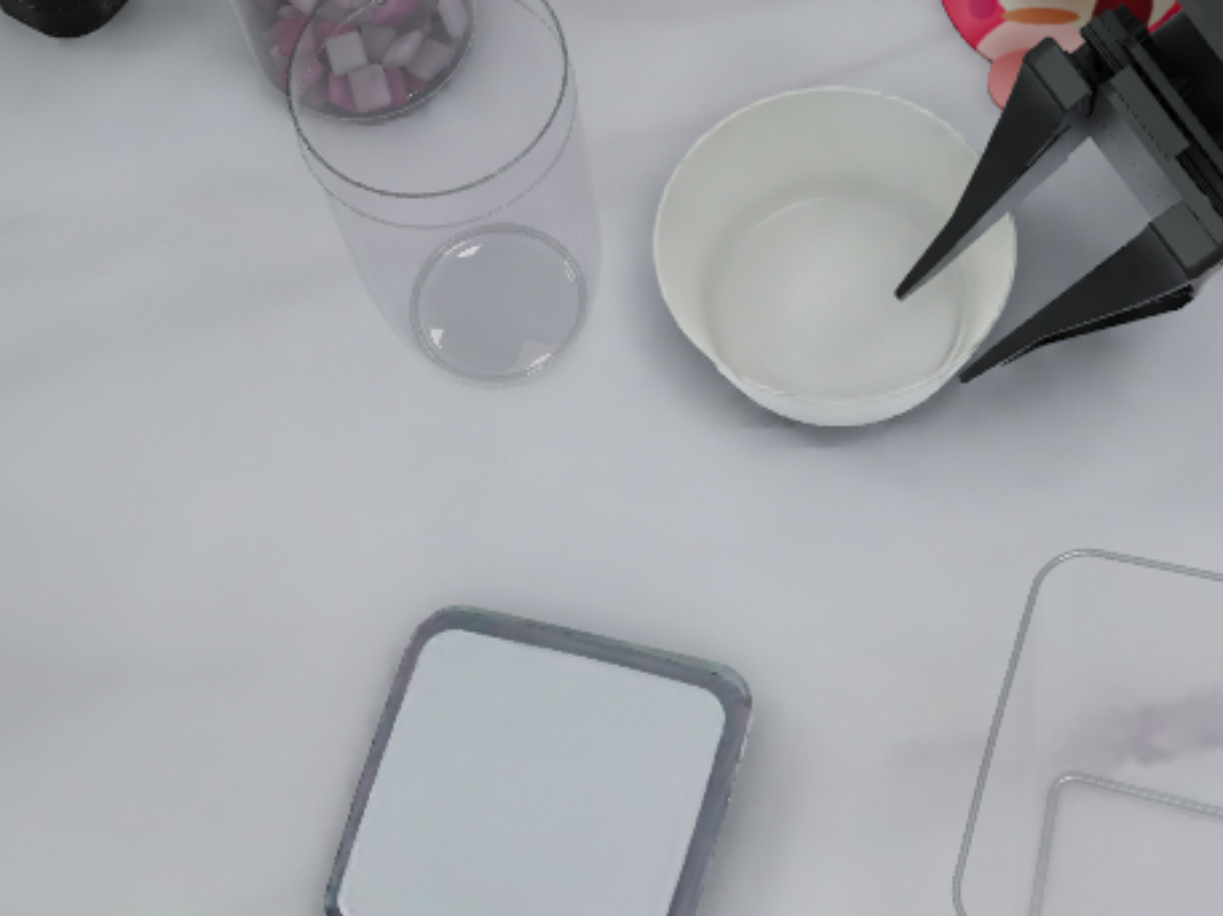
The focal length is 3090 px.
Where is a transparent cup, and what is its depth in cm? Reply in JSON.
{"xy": [504, 279], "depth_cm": 96.9}
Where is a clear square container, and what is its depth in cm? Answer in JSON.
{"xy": [1122, 855], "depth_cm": 99.6}
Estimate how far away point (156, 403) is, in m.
1.065
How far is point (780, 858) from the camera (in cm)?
100.2
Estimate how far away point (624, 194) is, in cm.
108.2
